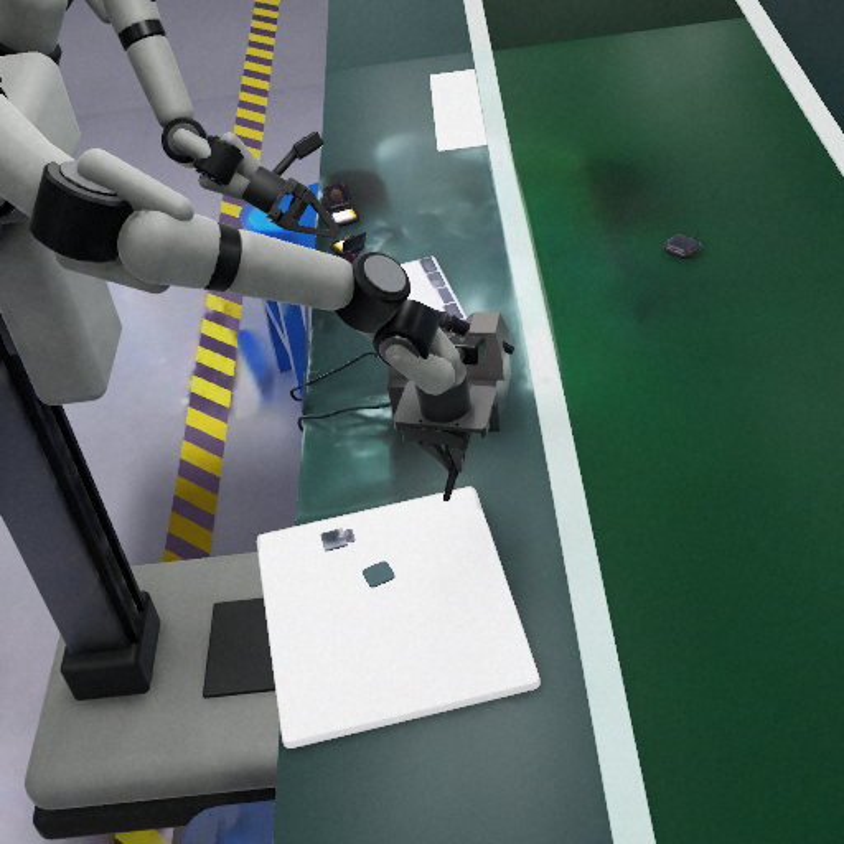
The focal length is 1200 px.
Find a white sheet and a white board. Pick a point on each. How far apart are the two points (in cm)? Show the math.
White sheet: pixel (462, 88), depth ≈ 225.5 cm
White board: pixel (317, 638), depth ≈ 129.5 cm
Difference in the image plane ≈ 88.2 cm
Depth difference = 225.5 - 129.5 = 96.0 cm
Straight-line distance = sqrt(difference in the image plane^2 + depth difference^2) = sqrt(88.2^2 + 96.0^2) = 130.4 cm
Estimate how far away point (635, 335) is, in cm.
164.5
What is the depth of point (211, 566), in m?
2.179
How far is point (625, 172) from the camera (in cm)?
196.8
